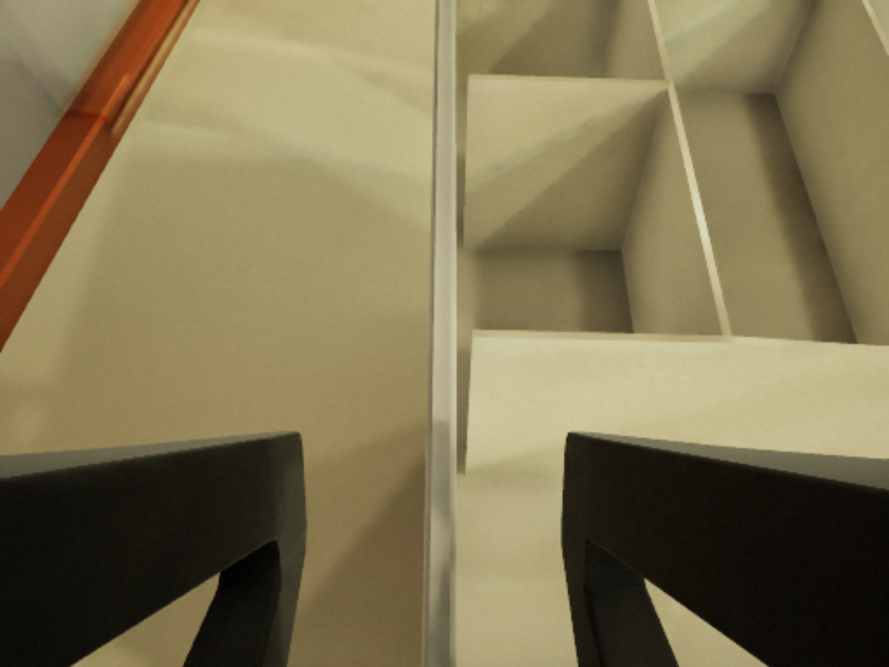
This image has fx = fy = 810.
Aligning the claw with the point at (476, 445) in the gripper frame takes 8 mm to the right and 24 mm down.
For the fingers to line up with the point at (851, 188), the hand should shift 100 mm to the right.
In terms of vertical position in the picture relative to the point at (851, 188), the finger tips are further down.
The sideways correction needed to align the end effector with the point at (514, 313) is 18 mm to the right.
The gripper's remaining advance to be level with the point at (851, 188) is 114 mm.
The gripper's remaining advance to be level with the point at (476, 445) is 64 mm.
